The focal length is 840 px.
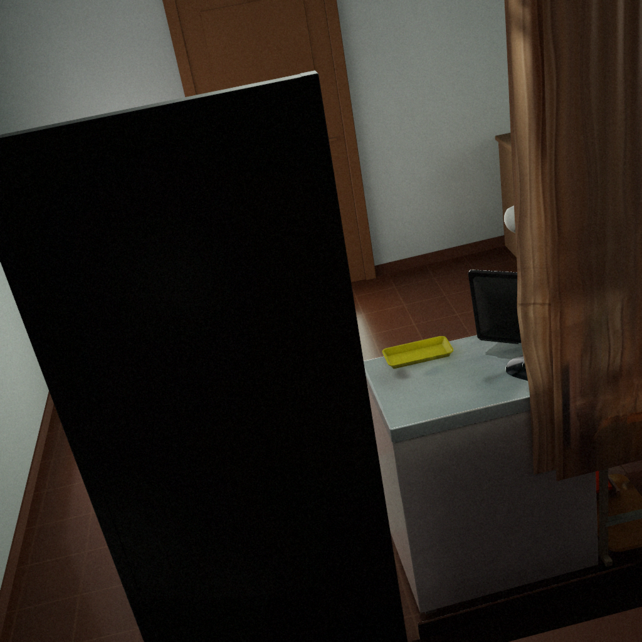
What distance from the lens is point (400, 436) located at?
2.776 metres

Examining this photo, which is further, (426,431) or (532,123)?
(426,431)

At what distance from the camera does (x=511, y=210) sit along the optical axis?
3.230 metres

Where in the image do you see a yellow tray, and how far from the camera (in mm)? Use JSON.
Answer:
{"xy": [401, 353], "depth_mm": 3180}

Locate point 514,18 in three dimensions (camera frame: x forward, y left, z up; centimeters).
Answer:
(224.4, -51.6, 80.7)

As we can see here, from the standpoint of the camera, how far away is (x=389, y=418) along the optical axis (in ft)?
9.249

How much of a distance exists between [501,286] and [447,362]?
1.258 feet

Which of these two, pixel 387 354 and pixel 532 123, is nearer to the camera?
pixel 532 123

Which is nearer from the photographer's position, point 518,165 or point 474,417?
point 518,165

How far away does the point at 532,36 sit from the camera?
224.3 cm

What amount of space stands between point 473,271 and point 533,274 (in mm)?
305

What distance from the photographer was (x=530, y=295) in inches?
104.63

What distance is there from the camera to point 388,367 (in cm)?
311.0

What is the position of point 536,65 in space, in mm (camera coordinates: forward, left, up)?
(2286, -585, 694)

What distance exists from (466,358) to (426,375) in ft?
0.581

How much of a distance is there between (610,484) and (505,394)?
864 millimetres

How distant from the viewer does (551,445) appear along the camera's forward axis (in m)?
2.881

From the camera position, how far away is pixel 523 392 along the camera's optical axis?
2.829 metres
